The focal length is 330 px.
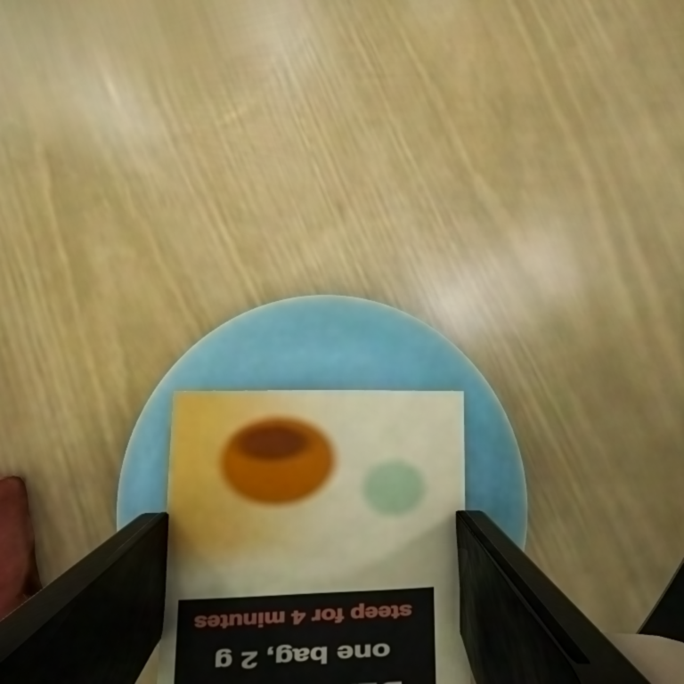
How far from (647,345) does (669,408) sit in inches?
1.29

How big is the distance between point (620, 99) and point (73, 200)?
0.296 metres

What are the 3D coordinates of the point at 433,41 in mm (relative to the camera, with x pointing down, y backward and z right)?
(-162, -177, 49)

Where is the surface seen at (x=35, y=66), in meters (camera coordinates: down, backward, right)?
(-0.153, -0.181, -0.170)

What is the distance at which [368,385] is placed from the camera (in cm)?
10.0

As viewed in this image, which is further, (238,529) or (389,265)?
(389,265)

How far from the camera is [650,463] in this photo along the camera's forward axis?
161 mm

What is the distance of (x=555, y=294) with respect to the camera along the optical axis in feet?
0.549

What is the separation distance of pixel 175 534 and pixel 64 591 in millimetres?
21

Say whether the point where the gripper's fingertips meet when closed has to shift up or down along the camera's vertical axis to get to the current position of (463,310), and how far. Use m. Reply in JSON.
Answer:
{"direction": "up", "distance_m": 0.061}

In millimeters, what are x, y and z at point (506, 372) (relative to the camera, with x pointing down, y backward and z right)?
(16, -166, 83)

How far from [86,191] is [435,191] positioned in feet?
0.613

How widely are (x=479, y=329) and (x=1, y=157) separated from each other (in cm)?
27.4

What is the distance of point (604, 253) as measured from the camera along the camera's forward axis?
16.8cm

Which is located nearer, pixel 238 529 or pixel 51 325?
pixel 238 529

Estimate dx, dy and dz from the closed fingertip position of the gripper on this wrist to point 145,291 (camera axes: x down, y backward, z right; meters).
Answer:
(-0.071, -0.106, -0.099)

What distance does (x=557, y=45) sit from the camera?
0.573ft

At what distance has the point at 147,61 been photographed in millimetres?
180

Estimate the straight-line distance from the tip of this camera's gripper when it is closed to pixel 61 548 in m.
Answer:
0.180

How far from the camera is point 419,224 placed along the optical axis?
0.171 metres

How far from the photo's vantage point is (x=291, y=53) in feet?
0.585

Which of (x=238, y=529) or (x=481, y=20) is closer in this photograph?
(x=238, y=529)

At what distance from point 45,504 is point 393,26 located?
1.023 ft

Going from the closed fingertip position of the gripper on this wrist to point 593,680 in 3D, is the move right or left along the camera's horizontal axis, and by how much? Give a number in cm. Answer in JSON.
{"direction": "right", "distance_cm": 2.7}

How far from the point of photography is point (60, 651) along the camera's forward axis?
0.037 meters
